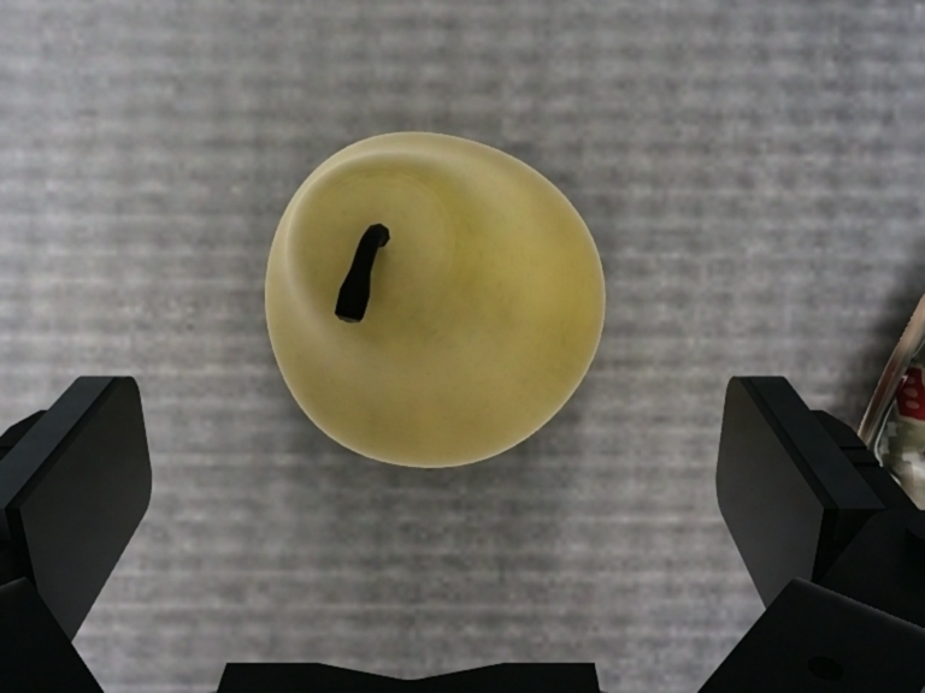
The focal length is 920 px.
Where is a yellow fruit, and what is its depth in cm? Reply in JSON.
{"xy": [405, 343], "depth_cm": 15.4}
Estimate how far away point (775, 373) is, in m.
0.24
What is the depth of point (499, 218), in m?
0.16
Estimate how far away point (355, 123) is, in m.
0.24
